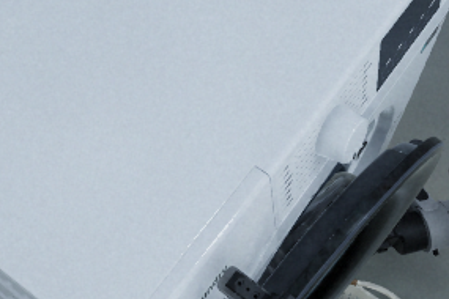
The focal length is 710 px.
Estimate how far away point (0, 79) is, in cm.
65.9
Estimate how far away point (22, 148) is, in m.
0.62
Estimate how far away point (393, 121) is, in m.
1.03
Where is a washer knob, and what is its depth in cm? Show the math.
Pixel: (337, 145)
Opposite edges: (330, 158), (353, 111)
Size in pixels = √((353 - 330)² + (158 - 111)²) = 52 px
Real size ≈ 4.9 cm
Depth = focal length · real size / size in pixels = 710 · 4.9 / 52 = 66.9 cm
